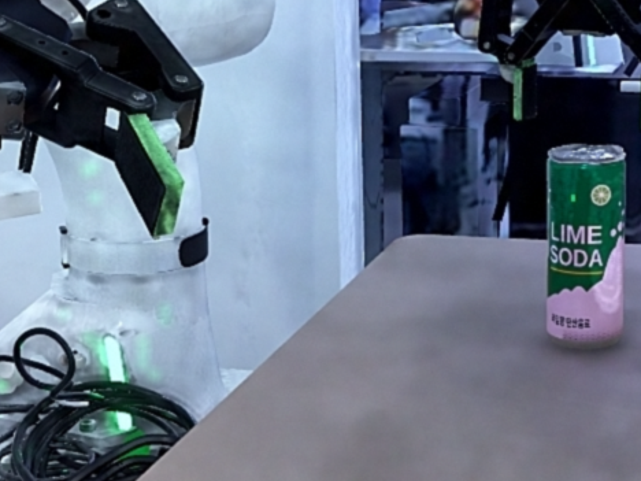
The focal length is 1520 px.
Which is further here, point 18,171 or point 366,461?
point 366,461

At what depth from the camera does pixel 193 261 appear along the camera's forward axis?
47.35 inches

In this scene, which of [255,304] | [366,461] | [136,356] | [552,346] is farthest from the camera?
[255,304]

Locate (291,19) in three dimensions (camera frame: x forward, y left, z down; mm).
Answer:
(2173, 42, -313)

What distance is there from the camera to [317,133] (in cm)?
220.2

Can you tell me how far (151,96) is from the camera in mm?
518

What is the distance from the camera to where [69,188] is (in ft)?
3.889

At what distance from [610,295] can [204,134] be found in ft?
4.247

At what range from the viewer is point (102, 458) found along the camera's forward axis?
3.559 ft

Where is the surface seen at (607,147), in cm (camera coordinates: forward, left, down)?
(105.0, -19.8, -6.4)

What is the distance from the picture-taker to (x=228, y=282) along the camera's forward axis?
230.6cm

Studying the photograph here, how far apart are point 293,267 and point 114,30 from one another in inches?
67.87

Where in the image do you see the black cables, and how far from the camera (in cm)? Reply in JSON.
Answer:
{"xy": [144, 440], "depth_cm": 109.6}

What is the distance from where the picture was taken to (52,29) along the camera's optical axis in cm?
54.0

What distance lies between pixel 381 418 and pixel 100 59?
1.406ft

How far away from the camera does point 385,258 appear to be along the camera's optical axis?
1.295 meters

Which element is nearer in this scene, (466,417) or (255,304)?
(466,417)

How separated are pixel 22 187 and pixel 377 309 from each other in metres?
0.550
